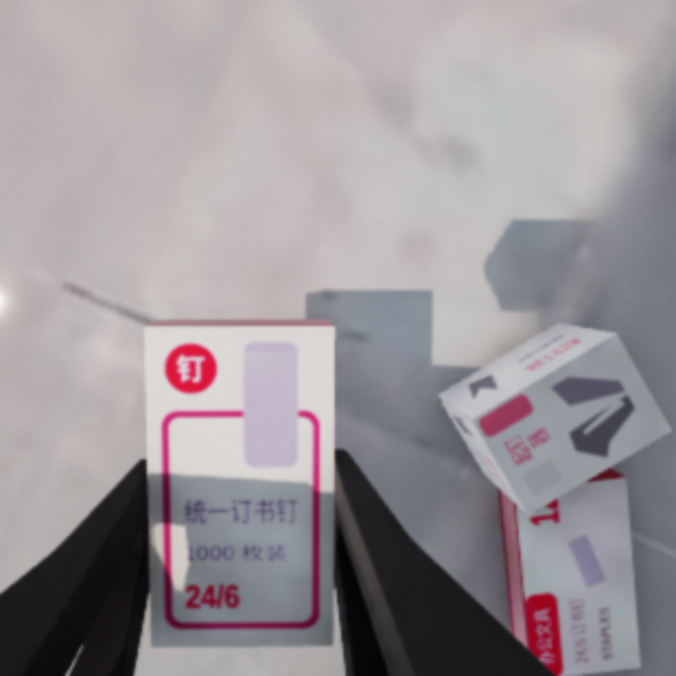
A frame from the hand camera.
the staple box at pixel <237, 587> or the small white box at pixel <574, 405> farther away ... the small white box
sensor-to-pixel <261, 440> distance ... 106 millimeters
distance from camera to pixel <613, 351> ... 169 millimeters
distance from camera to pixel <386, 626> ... 70 millimeters
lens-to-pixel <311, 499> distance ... 109 millimeters
